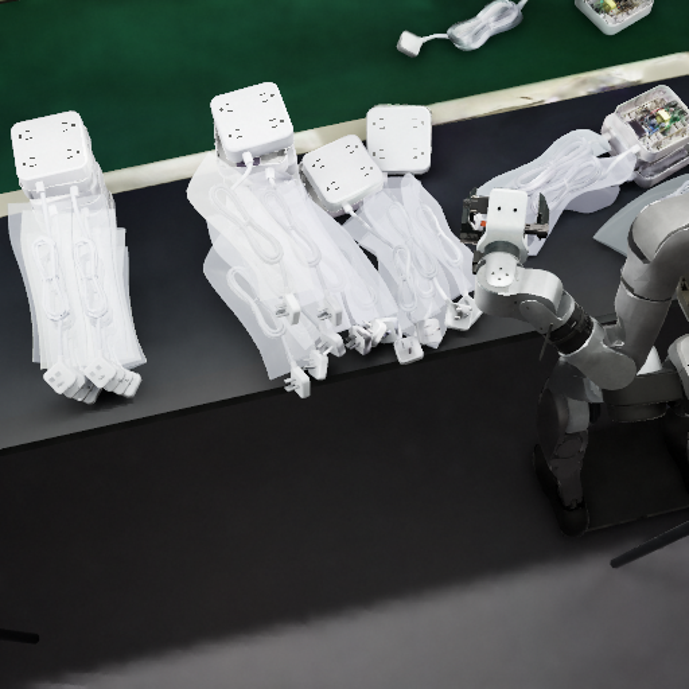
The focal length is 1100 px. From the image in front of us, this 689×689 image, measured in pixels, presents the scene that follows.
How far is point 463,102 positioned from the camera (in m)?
1.79

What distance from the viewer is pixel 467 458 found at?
7.581ft

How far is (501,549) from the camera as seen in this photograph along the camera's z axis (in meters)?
2.23

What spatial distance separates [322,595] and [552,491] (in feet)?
1.66

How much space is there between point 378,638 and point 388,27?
1152 millimetres

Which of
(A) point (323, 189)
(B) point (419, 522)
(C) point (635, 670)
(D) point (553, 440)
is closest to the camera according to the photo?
(A) point (323, 189)

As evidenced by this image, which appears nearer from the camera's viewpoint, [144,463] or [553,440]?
[553,440]

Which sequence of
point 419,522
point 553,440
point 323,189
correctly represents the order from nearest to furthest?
point 323,189
point 553,440
point 419,522

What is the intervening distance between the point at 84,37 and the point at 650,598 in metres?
1.50

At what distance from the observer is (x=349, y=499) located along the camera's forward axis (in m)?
2.28

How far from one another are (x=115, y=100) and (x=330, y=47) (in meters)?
0.37

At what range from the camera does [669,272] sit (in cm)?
131.0

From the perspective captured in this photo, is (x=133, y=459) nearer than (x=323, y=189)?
No

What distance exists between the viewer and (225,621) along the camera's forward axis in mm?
2180

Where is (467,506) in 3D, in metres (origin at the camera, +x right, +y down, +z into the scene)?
(0.254, 0.334, 2.266)

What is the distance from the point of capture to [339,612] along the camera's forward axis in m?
2.18

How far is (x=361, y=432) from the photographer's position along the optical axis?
234.3 centimetres

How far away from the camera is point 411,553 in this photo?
222.7 centimetres

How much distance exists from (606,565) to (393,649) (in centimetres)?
45.9

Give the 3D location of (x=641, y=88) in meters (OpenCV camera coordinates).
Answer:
(0.485, -0.419, 1.797)

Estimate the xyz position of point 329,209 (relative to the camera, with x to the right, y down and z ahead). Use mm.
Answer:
(-24, -206, 1677)

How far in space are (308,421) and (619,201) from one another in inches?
35.85

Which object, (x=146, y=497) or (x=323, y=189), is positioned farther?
(x=146, y=497)
